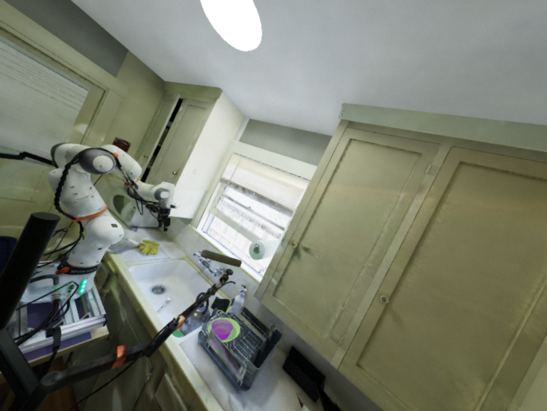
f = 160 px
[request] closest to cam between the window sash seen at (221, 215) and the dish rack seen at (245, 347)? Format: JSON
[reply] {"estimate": "dish rack"}
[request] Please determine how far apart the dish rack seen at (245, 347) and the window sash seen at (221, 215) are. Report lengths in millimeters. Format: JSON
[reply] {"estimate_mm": 1066}
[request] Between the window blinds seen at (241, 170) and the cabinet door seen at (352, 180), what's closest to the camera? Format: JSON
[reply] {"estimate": "cabinet door"}
